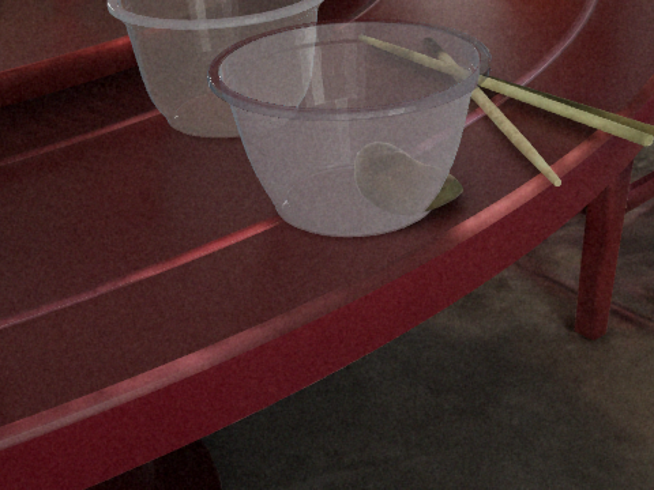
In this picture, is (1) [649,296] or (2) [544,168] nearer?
(2) [544,168]

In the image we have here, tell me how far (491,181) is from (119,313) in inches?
7.39

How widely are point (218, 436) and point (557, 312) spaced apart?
61.9 centimetres

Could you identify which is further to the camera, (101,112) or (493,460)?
(493,460)

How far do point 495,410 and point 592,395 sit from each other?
0.150m

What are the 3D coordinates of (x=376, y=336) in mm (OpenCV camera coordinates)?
(21, 38, 428)

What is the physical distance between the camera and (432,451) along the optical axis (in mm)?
1458

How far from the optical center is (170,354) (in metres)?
0.376

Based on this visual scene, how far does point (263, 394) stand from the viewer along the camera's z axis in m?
0.398

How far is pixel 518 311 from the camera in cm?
175.7

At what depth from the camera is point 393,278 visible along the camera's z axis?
423 millimetres

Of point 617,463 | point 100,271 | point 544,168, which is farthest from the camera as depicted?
point 617,463

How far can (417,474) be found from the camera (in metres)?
1.418

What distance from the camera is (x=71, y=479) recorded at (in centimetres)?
36.2

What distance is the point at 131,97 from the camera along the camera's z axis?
61.4 centimetres

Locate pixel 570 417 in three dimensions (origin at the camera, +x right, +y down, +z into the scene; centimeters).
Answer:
(35.5, 25.1, 150.5)

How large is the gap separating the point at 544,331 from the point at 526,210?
1.257 meters
